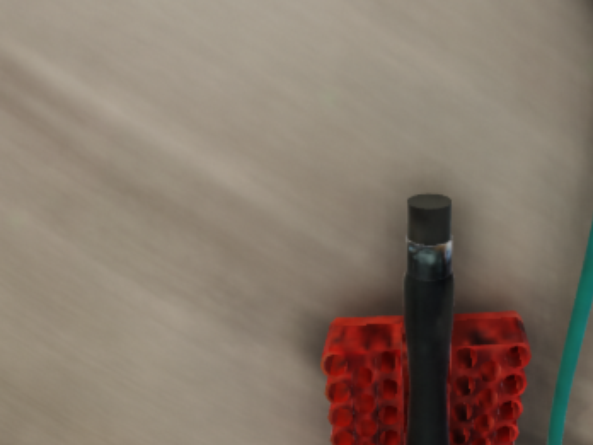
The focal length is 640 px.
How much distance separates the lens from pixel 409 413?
0.477 feet

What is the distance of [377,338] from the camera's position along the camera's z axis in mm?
147

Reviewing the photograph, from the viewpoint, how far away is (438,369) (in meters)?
0.137

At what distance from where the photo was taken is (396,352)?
14.3 centimetres

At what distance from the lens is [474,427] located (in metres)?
0.149

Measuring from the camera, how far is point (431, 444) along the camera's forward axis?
14.4 centimetres

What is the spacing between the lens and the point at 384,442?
0.155 m
